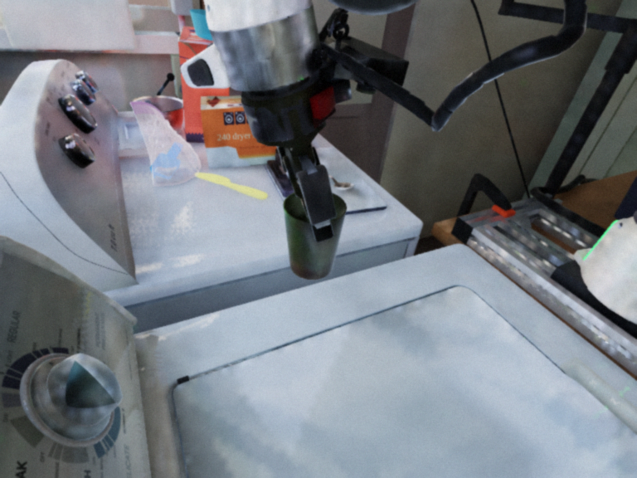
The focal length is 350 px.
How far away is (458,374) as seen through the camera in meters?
0.416

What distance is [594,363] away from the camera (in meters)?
0.459

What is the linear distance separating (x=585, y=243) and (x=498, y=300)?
283mm

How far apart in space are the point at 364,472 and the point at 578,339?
36.4cm

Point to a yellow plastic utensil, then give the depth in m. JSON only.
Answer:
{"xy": [245, 189], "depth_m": 0.708}

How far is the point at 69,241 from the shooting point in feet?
1.392

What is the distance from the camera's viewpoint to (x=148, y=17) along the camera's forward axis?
1013mm

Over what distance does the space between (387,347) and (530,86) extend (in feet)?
6.565

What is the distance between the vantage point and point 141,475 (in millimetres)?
279

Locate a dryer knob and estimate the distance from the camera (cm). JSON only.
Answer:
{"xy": [70, 105], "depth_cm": 61.7}

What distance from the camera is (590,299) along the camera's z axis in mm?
509

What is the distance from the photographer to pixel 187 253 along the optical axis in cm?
54.8

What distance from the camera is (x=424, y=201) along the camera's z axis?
2.033 meters

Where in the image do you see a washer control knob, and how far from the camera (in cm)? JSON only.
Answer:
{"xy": [90, 399], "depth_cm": 25.1}

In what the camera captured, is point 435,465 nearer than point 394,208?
Yes

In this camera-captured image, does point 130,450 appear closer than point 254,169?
Yes

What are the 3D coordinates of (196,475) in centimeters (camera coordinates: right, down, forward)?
(-10.9, 21.0, 31.6)

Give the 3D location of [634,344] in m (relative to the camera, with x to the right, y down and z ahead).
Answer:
(0.406, 0.136, 0.456)

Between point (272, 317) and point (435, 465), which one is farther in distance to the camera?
point (272, 317)

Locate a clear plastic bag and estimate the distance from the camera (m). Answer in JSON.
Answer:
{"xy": [182, 158], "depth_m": 0.693}

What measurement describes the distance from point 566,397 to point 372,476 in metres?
0.257
